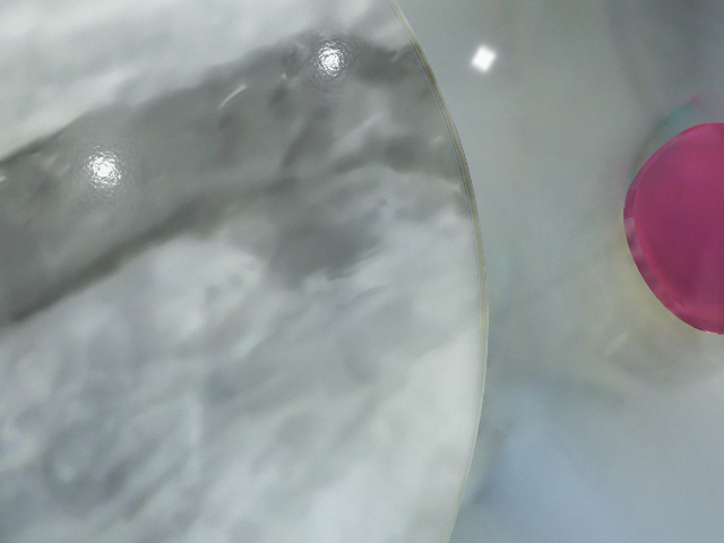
Relative to the camera, point x=721, y=201 sits at a depth of 867 mm.
Point x=699, y=129 sits 893 mm from the camera.
The camera is separated from point x=721, y=141 by 893 mm.
Looking through the camera, point x=692, y=241 is about 844 mm away.
